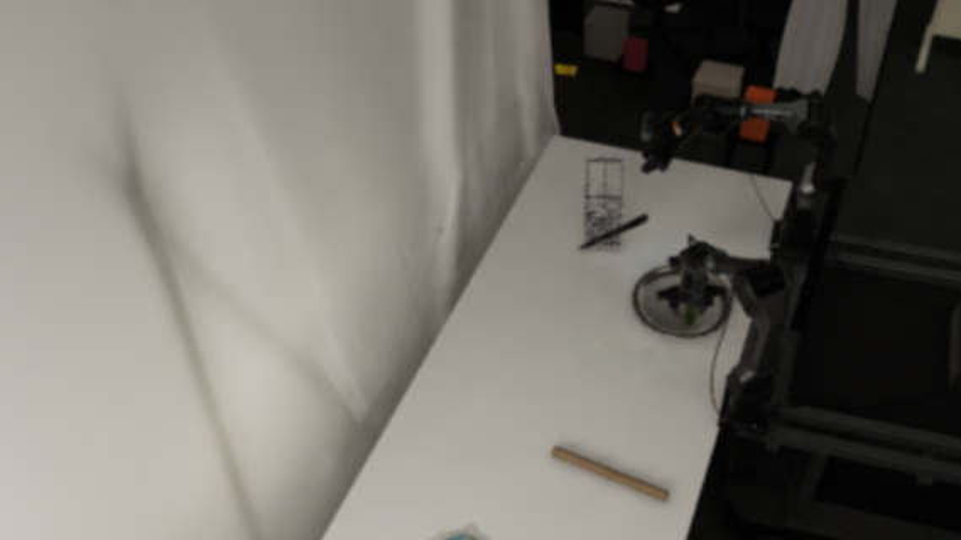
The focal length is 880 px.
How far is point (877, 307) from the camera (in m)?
2.28
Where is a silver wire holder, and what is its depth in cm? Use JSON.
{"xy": [608, 223], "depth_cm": 252.0}
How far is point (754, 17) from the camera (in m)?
3.80
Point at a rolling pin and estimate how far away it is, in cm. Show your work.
Pixel: (571, 456)
Edges: (552, 450), (666, 496)
Apparent size = √((666 - 552)² + (496 - 450)²) = 123 px
Real size ≈ 27.8 cm
Distance = focal length · real size / apparent size = 880 · 27.8 / 123 = 198.9 cm
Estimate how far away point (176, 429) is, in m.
1.55
